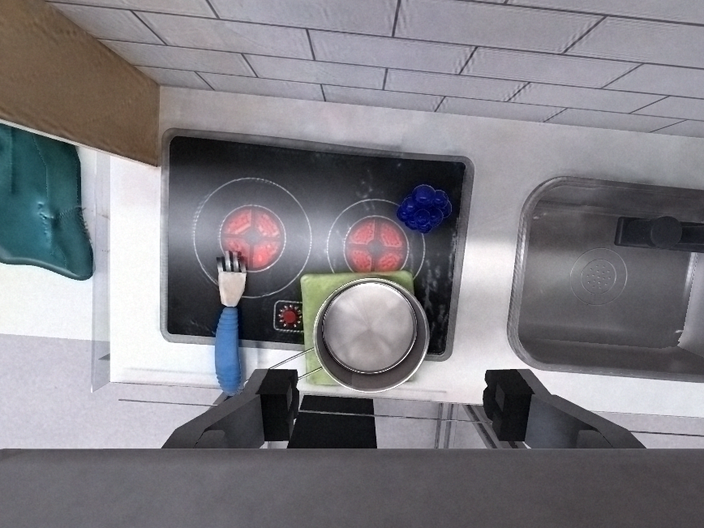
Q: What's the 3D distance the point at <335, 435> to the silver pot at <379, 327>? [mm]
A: 335 mm
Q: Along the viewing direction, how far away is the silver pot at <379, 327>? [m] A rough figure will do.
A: 0.32 m
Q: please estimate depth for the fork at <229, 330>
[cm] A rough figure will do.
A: 32 cm
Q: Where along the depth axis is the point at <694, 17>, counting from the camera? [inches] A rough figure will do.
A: 6 in
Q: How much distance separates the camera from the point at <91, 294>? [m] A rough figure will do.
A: 0.88 m
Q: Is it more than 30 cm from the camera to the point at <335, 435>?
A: yep
